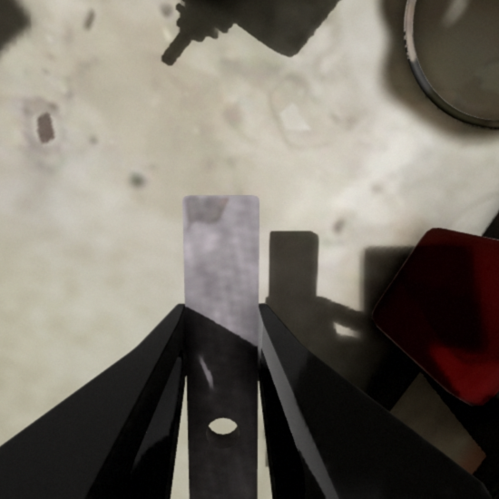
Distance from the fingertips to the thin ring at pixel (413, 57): 16.7 centimeters.
